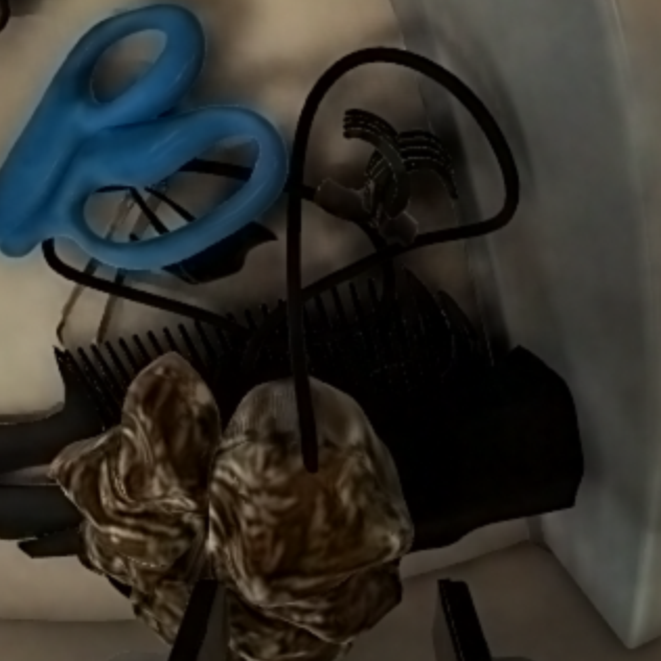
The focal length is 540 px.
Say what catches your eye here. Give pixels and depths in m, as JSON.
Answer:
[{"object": "patterned scrunchie", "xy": [168, 507], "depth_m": 0.127}, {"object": "blue scissors", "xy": [53, 187], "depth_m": 0.118}]

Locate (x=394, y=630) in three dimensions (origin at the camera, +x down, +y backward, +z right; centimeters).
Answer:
(12.2, -19.4, 2.4)

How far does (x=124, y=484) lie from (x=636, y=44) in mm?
136

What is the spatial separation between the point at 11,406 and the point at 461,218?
0.532ft

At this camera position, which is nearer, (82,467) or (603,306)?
(603,306)

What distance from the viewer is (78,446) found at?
0.14m

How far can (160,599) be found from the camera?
14.3 centimetres

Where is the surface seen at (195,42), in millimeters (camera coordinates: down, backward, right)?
(-61, -103, -30)

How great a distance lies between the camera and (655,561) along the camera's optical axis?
0.12 m

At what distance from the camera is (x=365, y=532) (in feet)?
0.38

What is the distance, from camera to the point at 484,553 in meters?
0.21

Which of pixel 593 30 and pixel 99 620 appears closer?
pixel 593 30

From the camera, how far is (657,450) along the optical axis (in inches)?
3.80

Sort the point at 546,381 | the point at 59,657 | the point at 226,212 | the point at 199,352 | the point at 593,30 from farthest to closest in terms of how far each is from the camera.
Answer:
the point at 59,657
the point at 199,352
the point at 546,381
the point at 226,212
the point at 593,30

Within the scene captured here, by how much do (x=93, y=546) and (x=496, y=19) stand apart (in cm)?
17.9

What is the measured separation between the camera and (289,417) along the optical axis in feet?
0.38

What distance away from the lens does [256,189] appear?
4.30 inches

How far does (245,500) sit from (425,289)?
7.3 centimetres
